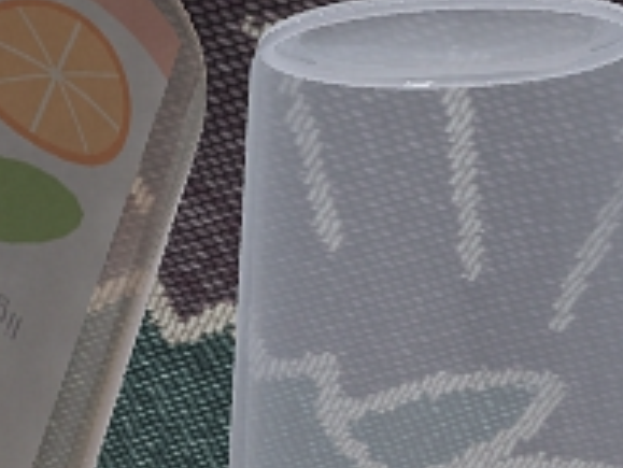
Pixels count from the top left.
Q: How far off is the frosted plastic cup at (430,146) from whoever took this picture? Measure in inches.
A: about 7.3 inches
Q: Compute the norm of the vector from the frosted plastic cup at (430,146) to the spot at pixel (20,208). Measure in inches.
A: about 4.0 inches
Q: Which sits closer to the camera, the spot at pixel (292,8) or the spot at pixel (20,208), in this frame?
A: the spot at pixel (20,208)
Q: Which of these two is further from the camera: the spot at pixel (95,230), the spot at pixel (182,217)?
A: the spot at pixel (182,217)
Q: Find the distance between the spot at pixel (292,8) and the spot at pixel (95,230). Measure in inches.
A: about 2.9 inches
